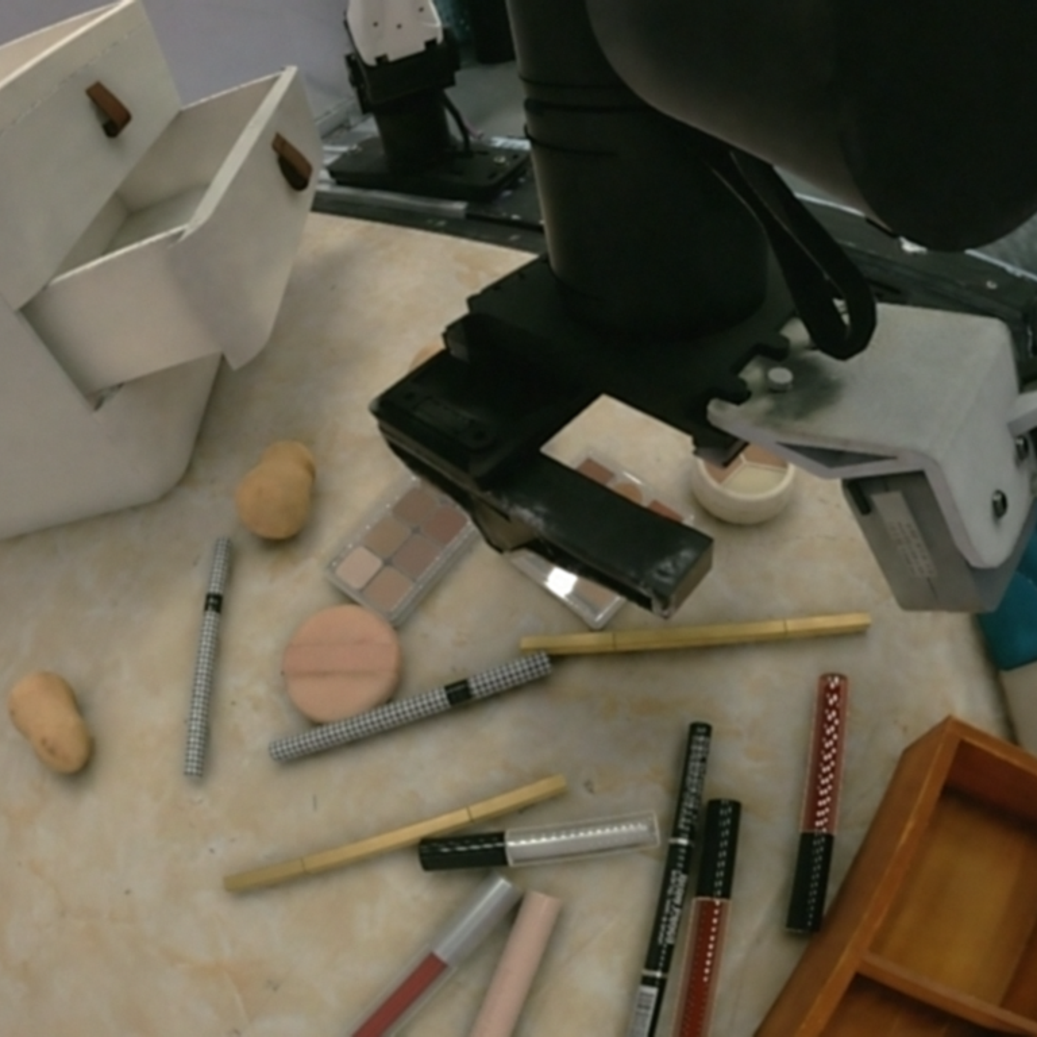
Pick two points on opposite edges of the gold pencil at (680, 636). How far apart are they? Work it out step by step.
Real size ≈ 7.4 cm
Edge pixels: (613, 641), (785, 629)
Size in pixels = √((785 − 613)² + (641 − 629)²) = 172 px
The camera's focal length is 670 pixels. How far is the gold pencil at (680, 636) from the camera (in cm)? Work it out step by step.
Depth = focal length × real size / size in pixels = 670 × 7.4 / 172 = 28.8 cm
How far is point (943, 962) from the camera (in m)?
0.18
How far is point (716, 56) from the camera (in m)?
0.06
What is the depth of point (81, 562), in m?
0.35
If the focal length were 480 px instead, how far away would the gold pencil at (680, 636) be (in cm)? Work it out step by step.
Depth = focal length × real size / size in pixels = 480 × 7.4 / 172 = 20.7 cm
